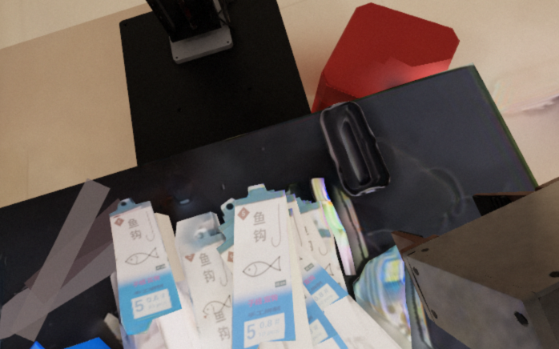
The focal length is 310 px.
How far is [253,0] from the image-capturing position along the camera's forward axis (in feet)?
2.865

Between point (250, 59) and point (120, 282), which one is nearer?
point (120, 282)

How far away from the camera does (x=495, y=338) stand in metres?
0.130

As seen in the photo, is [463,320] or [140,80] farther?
[140,80]

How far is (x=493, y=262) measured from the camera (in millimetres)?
137

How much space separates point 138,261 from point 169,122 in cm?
57.4

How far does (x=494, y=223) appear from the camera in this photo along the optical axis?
0.579 ft

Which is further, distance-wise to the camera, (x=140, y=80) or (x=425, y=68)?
(x=140, y=80)

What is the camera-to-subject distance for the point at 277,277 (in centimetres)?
27.7

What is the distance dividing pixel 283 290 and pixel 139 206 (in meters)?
0.184

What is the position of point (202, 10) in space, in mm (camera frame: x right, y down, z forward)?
(-202, -428, 789)

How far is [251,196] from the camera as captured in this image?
1.083ft

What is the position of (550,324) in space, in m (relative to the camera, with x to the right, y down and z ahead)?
(0.092, 0.051, 0.107)

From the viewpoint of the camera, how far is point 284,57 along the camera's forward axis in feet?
2.679

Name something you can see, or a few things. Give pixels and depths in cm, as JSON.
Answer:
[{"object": "black plastic holder", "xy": [371, 173], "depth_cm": 35.4}, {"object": "translucent strip", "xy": [82, 280], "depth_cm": 37.3}]

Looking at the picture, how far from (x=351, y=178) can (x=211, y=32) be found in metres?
0.679

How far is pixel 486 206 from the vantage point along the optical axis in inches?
10.32
